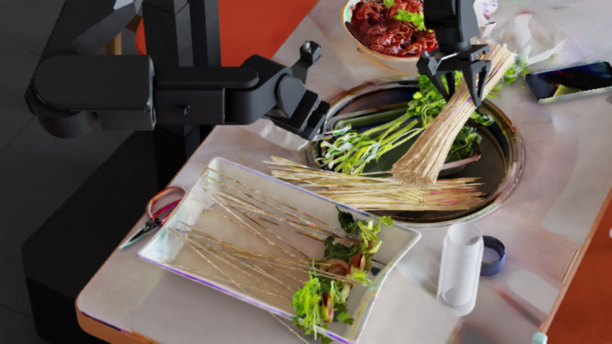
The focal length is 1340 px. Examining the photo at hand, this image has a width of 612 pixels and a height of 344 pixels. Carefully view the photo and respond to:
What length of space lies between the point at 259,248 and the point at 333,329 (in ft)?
0.65

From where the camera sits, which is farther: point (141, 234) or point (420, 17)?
point (420, 17)

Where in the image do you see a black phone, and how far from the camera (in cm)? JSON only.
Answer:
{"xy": [581, 77], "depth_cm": 255.8}

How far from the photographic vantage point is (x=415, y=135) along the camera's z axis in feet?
8.33

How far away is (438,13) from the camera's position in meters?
2.27

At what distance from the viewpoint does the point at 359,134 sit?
2.46 m

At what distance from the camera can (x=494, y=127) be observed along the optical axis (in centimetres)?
250.0

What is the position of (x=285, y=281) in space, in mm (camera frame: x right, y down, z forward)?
(-33, 179, 2186)

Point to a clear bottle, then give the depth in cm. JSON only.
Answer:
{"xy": [468, 263], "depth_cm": 206.3}

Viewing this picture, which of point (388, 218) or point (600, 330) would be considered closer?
point (388, 218)

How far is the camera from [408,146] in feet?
8.26

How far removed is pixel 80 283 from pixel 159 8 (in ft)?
2.28

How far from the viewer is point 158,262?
214.3 centimetres

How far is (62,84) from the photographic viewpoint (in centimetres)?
190.0

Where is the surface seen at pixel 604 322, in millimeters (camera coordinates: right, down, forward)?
(566, 285, 2535)

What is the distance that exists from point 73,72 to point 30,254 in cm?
107.5

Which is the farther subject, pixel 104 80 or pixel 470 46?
pixel 470 46

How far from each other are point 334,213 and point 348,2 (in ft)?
1.87

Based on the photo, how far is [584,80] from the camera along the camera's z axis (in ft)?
8.37
